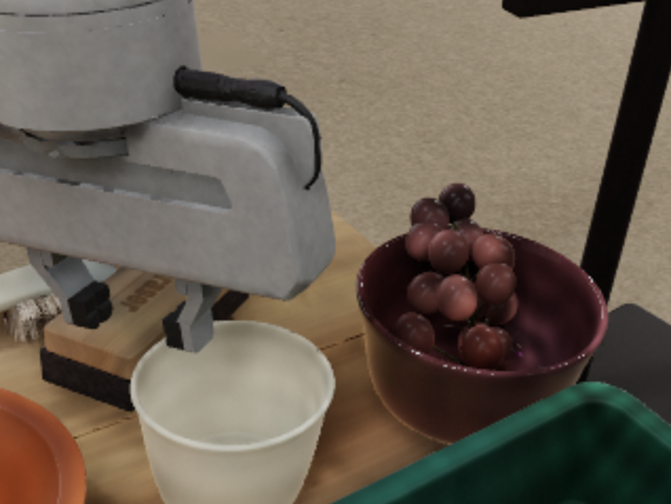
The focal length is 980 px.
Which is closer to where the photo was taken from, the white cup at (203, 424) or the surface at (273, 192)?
The surface at (273, 192) is nearer.
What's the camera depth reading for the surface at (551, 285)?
That's 23.1 in.
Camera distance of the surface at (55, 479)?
Close to 18.1 in.
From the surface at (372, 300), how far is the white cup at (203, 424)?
Estimated: 4.4 in.
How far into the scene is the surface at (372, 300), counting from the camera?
Looks like 22.3 in.
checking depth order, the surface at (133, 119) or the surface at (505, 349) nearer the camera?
The surface at (133, 119) is nearer.
